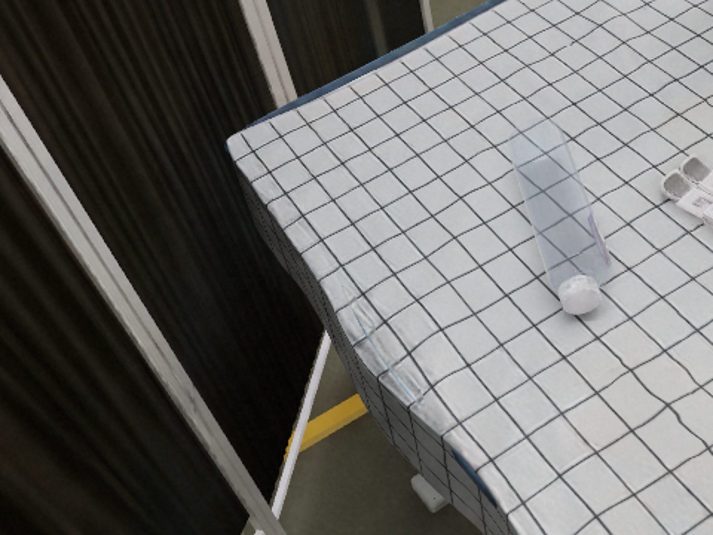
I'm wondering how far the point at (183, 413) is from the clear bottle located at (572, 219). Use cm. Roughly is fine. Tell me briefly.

58 centimeters

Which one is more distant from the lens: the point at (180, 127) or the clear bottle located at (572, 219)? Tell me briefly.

The point at (180, 127), it's more distant.

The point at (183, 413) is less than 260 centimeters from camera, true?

Yes

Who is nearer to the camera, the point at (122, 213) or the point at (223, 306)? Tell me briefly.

The point at (122, 213) is closer.

